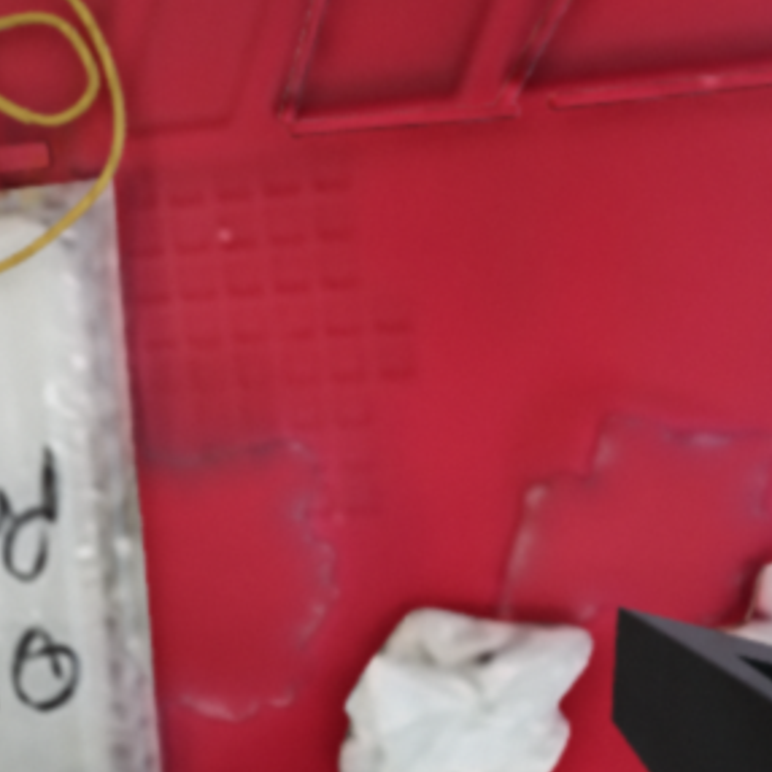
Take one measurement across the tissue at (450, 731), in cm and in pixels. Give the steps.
Actual size ≈ 4.1 cm
Endpoints: (351, 719), (565, 745)
Size in pixels = √((565 − 351)² + (745 − 719)²) = 216 px
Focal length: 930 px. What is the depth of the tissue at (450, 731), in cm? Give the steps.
Distance from the camera = focal length × actual size / size in pixels = 930 × 4.1 / 216 = 17.7 cm
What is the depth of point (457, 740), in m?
0.175
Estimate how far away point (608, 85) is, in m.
0.153
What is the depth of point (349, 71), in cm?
15.8
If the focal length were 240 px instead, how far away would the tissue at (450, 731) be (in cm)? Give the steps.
Distance from the camera = focal length × actual size / size in pixels = 240 × 4.1 / 216 = 4.6 cm
